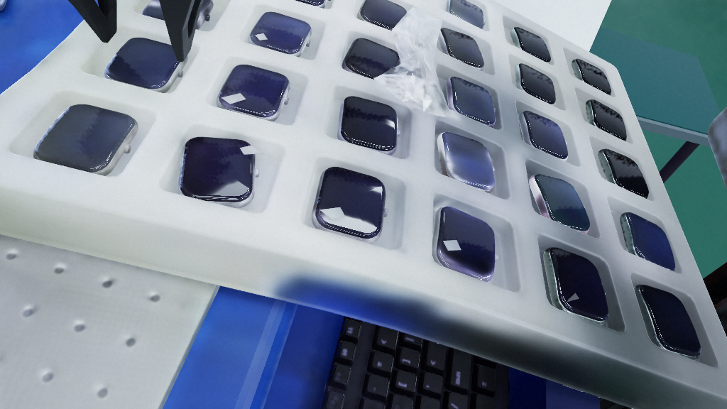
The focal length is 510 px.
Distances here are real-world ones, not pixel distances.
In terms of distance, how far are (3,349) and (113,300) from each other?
0.049m

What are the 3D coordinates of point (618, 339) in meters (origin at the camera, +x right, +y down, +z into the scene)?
(0.149, 0.079, 0.297)

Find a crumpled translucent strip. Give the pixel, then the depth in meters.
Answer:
(427, 90), 0.372 meters

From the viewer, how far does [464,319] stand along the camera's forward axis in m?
0.275

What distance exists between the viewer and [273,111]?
1.050 ft

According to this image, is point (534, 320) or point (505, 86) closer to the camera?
point (534, 320)

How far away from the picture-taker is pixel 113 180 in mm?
256

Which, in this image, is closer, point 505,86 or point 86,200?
point 86,200

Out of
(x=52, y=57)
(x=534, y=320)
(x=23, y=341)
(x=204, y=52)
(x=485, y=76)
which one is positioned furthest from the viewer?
(x=485, y=76)

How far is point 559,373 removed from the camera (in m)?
0.304

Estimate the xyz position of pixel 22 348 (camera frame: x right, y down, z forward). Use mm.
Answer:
(-160, 68, 238)

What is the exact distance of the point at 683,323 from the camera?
33.4 centimetres

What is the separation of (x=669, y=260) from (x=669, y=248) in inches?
0.54

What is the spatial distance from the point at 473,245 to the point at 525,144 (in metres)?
0.127

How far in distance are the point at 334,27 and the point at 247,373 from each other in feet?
0.863

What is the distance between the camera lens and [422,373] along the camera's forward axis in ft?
1.161

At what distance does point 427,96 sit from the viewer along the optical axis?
14.47 inches

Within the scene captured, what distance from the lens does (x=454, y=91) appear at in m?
0.394
